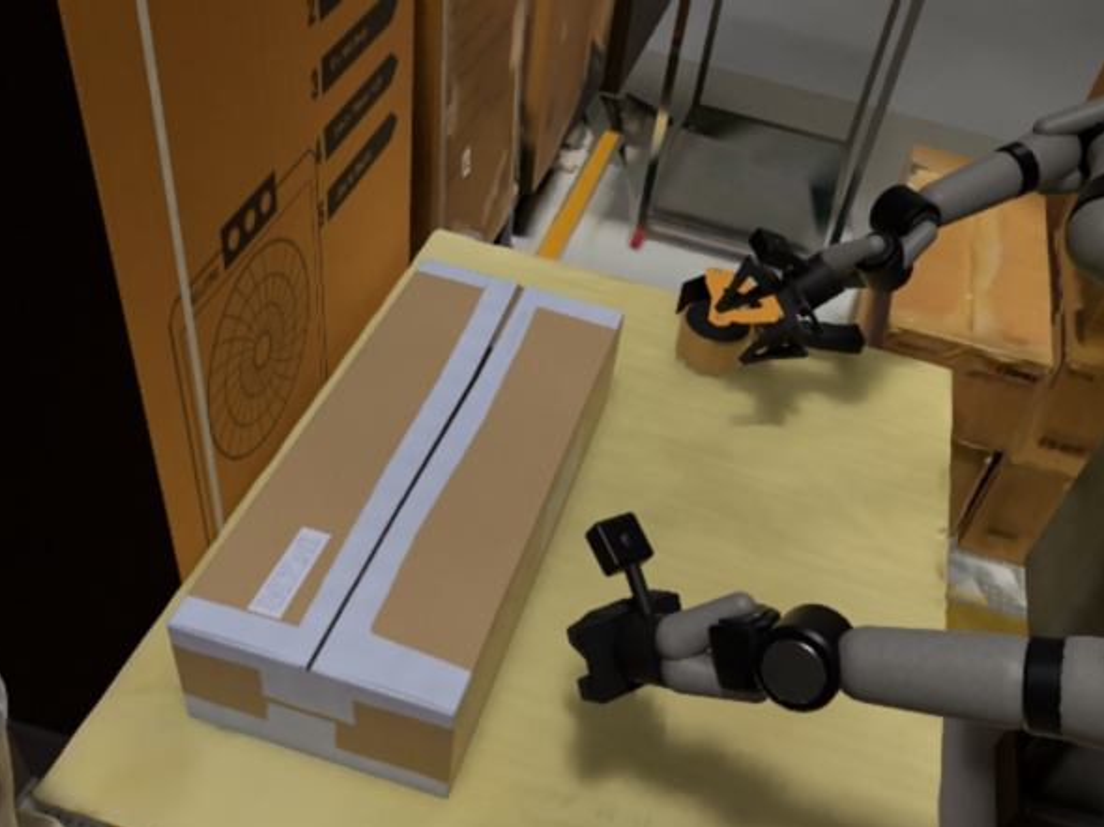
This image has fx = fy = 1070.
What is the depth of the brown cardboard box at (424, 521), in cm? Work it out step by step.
Physical size ≈ 28.4 cm
Endpoints: (278, 463), (540, 568)
Size in the image = √((540 - 278)² + (568 - 463)²) = 282 px
Depth = focal length · physical size / size in the image = 1070 · 28.4 / 282 = 107.8 cm
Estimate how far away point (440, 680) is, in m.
0.904
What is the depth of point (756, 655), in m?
0.756
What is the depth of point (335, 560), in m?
0.978
